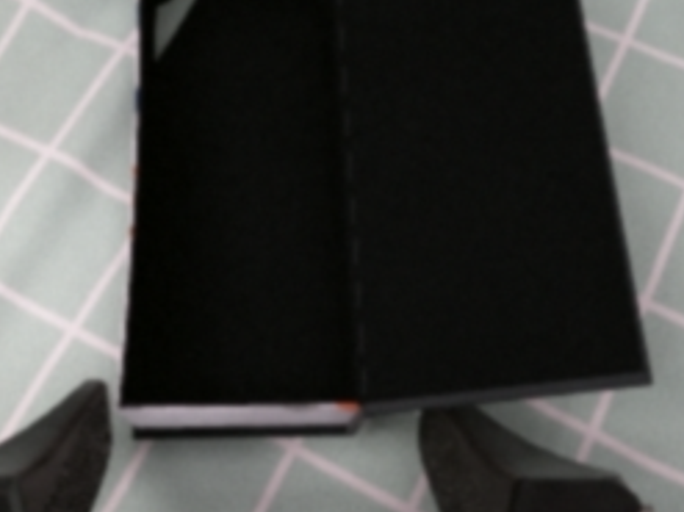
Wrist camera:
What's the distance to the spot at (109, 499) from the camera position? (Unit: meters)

Estimated at 0.197 m.

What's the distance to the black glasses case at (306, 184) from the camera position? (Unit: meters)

Estimated at 0.240 m.

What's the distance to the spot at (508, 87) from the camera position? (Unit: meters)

Estimated at 0.198 m.

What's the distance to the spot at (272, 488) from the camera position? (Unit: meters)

Estimated at 0.204 m.

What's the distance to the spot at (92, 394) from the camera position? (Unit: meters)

Estimated at 0.175 m.

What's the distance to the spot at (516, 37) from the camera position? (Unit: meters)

Estimated at 0.202 m.

